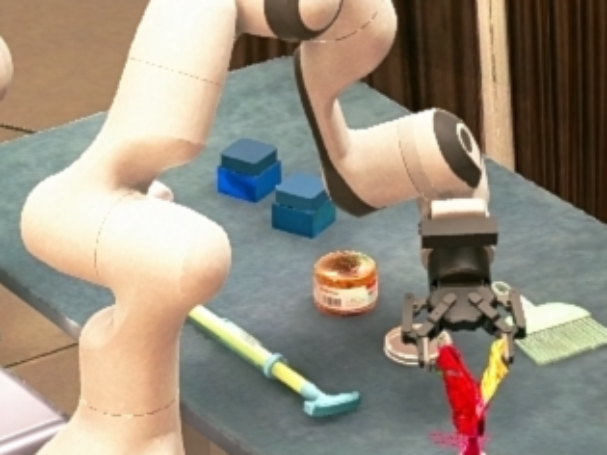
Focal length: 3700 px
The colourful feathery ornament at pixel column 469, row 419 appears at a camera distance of 4.25 m.
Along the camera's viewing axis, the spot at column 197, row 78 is 4.07 m out.
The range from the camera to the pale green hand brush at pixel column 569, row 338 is 4.57 m.
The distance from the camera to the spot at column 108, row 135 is 4.06 m.
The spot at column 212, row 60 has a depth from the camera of 4.05 m.
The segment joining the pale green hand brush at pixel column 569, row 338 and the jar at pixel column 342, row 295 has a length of 0.29 m.
